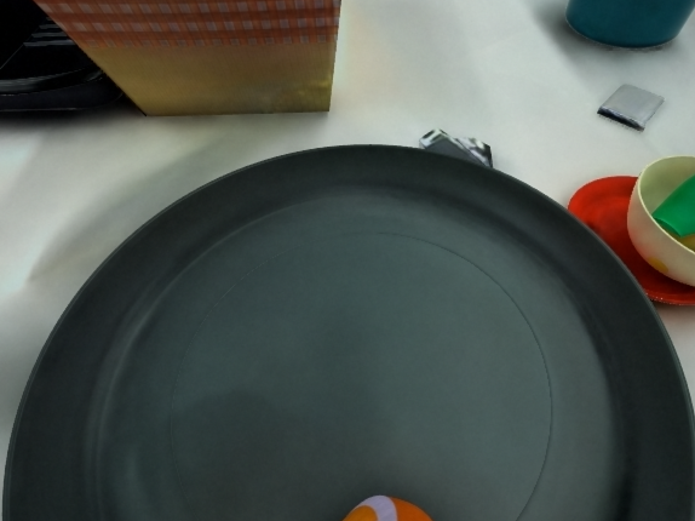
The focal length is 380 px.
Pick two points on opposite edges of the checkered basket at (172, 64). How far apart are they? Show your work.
True size ≈ 17.1 cm
Edge pixels: (47, 14), (340, 14)
Size in pixels = 340 - 47 = 293 px
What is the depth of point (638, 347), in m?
0.16
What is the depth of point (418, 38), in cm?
36.0
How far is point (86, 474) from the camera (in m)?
0.15
